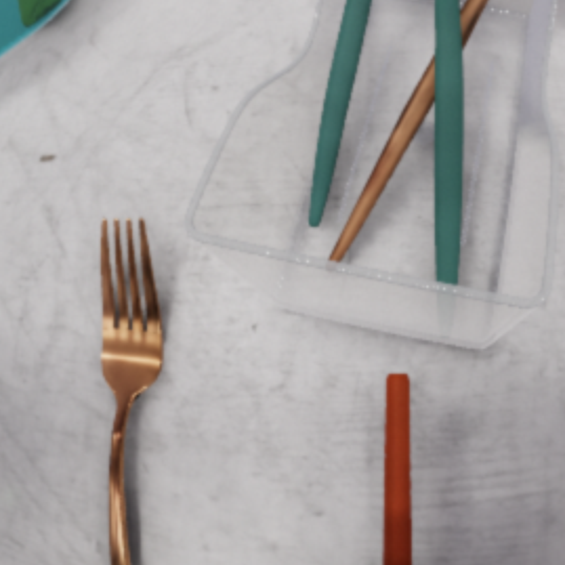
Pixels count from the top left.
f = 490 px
1. Say the depth of the spot at pixel (70, 362). Reply in plain English.
Measured from the camera, the spot at pixel (70, 362) is 18.3 cm away.
2. Along the viewing direction, how far away is the copper fork near (133, 360)? Reply in plain English.
The copper fork near (133, 360) is at a depth of 17.2 cm.
3. If I drew a straight line from the copper fork near (133, 360) to the spot at pixel (295, 503), how long would it be? Reply in plain English.
The distance separating the copper fork near (133, 360) and the spot at pixel (295, 503) is roughly 7.5 cm.
4. Find the depth of the spot at pixel (118, 414). Reply in plain English.
Measured from the camera, the spot at pixel (118, 414) is 16.3 cm away.
5. is the spot at pixel (295, 503) more distant from the lens than the spot at pixel (192, 242)
No.
6. Is the spot at pixel (5, 341) at less than 33 cm from the camera?
Yes.
7. Would you say the spot at pixel (89, 225) sits under 30 cm away from the camera?
Yes.
